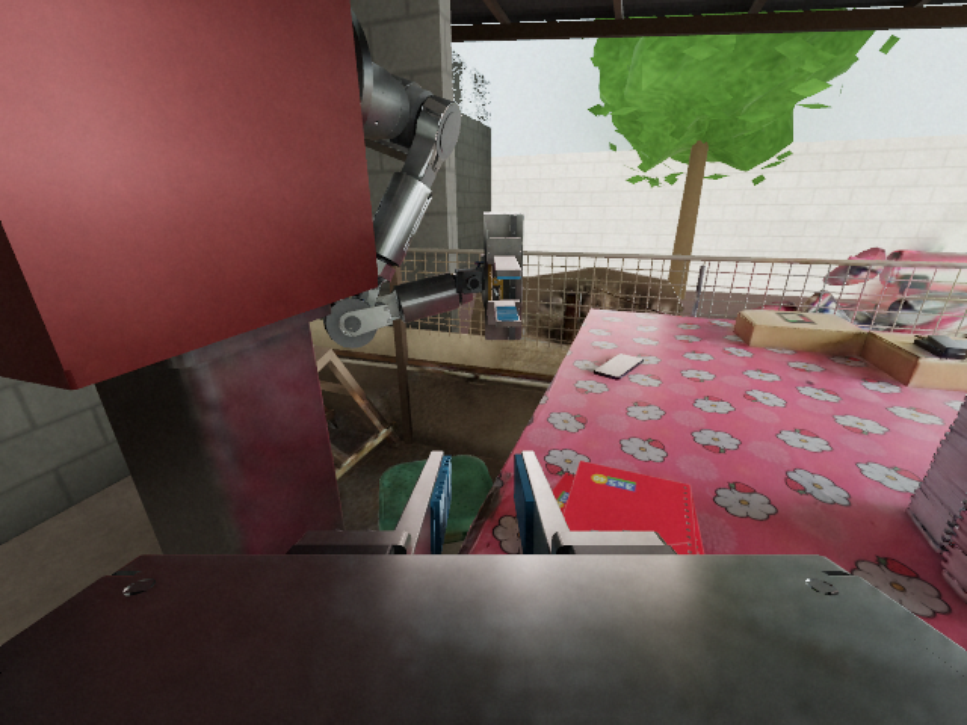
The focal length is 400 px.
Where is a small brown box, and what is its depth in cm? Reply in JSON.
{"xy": [907, 369], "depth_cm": 95.0}
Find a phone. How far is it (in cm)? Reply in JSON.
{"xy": [620, 367], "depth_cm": 104.5}
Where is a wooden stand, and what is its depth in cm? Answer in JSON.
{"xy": [355, 390], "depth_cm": 197.3}
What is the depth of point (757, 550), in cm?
50.6
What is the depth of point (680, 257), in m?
1.493
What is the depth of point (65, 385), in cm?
18.6
